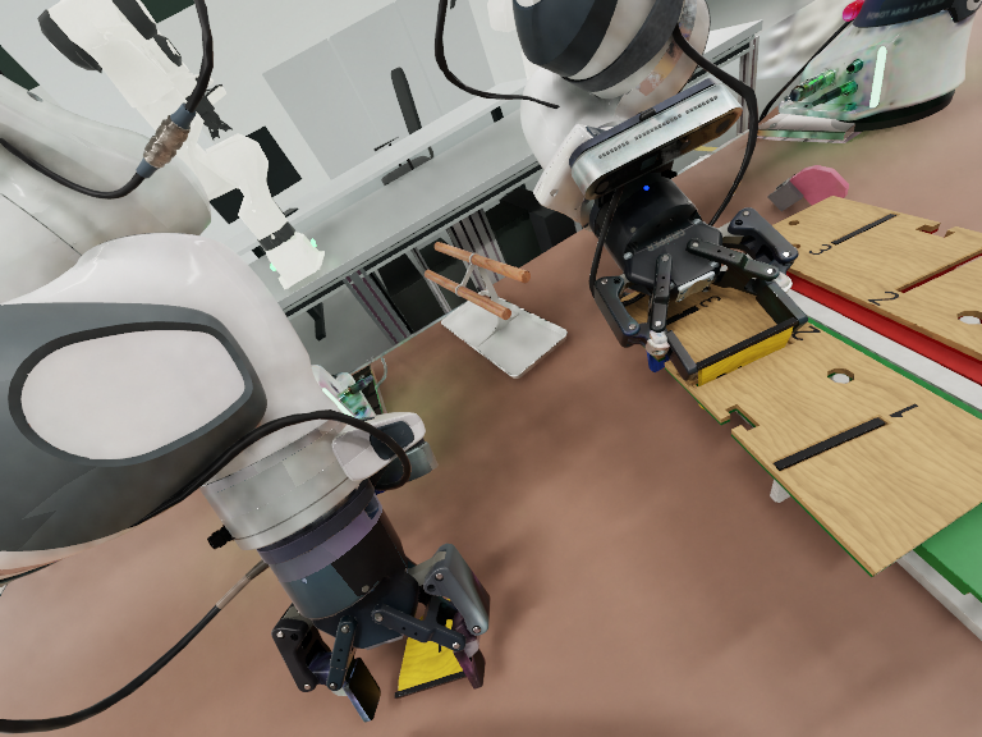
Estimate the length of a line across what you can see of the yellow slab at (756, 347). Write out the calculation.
Actual span ≈ 7.3 cm
Opposite edges: (698, 375), (792, 330)
Span in the image = √((792 - 698)² + (375 - 330)²) = 104 px
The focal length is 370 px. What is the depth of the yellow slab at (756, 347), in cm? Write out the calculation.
Depth = focal length × actual span / span in the image = 370 × 7.3 / 104 = 26.0 cm
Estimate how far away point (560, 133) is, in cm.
35.5
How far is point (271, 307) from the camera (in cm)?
22.4
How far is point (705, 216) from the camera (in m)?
0.60
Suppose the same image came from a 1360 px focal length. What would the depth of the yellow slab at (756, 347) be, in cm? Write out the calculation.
Depth = focal length × actual span / span in the image = 1360 × 7.3 / 104 = 95.5 cm
